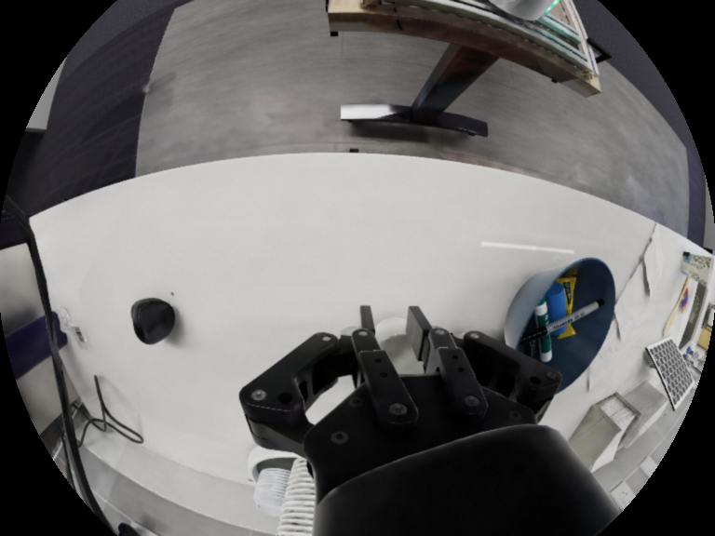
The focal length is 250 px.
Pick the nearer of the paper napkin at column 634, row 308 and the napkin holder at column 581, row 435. the paper napkin
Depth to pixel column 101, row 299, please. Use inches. roughly 9.5 in
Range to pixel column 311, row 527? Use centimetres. roughly 16.7 cm
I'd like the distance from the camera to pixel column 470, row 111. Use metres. roughly 0.937 m
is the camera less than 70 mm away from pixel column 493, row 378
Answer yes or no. no
